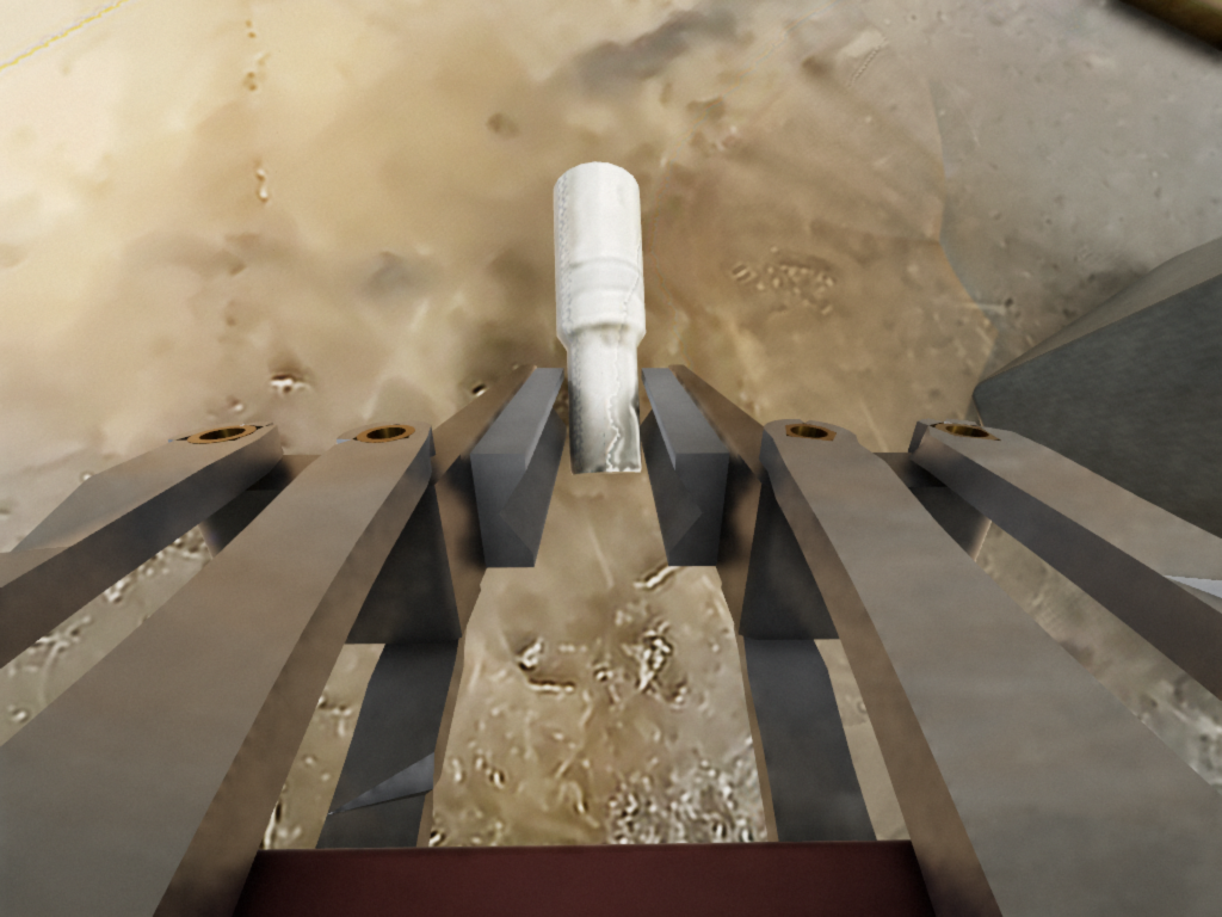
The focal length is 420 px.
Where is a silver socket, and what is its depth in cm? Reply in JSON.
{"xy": [604, 354], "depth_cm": 10.0}
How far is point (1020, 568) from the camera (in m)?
0.14
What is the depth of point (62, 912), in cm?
1.2
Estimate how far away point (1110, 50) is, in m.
0.16
